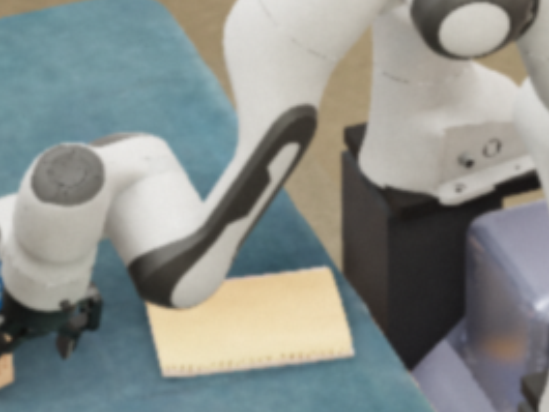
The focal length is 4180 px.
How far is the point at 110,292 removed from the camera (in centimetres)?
454.6

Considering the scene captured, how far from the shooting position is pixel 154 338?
4465 mm

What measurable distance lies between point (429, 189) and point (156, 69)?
425mm

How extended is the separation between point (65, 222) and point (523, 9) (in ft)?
1.581

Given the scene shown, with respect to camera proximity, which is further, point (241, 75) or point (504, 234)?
point (504, 234)

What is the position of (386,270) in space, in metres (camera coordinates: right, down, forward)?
(0.126, 0.072, 4.701)

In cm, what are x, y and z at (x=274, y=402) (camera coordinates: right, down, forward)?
(0.0, 20.6, 438.3)

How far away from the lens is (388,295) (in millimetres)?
4717

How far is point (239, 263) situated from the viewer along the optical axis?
15.042 feet

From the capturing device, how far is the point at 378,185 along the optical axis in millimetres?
4677

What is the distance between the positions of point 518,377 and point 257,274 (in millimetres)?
305

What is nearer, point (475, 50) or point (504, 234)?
point (475, 50)

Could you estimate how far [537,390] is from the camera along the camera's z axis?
171.72 inches

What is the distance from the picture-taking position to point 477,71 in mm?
4663

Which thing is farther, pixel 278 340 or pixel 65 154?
pixel 278 340

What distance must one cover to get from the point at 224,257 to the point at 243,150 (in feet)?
0.389

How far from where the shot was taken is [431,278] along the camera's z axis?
4.727 metres

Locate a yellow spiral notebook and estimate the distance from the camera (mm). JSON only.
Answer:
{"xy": [255, 328], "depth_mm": 4475}
